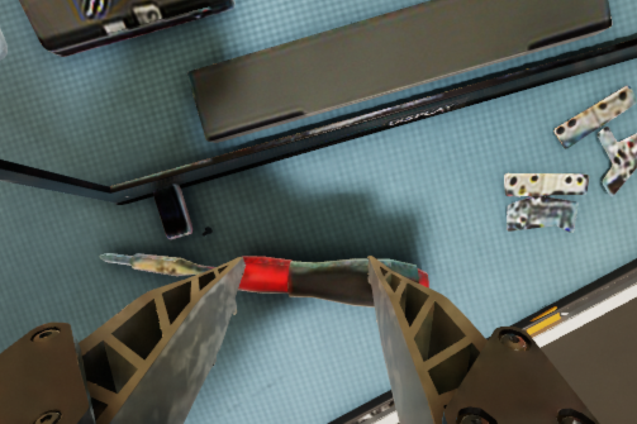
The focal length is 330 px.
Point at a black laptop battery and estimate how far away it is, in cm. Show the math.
Position in the image: (389, 66)
Edge pixels: (392, 11), (414, 87)
Size in pixels = √((414 - 392)² + (87 - 11)²) = 79 px
True size ≈ 3.7 cm
Depth = focal length × true size / size in pixels = 330 × 3.7 / 79 = 15.5 cm
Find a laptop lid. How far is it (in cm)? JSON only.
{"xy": [630, 267], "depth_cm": 17.9}
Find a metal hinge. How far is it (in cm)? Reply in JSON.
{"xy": [595, 119], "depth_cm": 17.3}
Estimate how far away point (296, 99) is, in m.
0.164
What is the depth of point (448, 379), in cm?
7.2
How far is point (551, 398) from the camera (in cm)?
5.3
